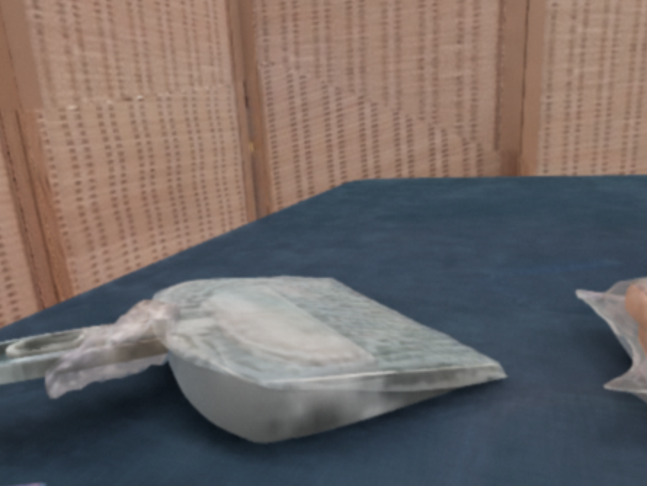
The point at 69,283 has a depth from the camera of 719 mm.
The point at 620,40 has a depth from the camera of 927 mm.
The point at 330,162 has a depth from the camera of 1042 mm.
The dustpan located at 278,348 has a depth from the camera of 192 mm.
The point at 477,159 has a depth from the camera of 954 mm.
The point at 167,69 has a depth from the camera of 871 mm.
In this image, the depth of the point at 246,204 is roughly 1090 mm.
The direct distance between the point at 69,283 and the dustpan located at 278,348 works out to 637 mm.
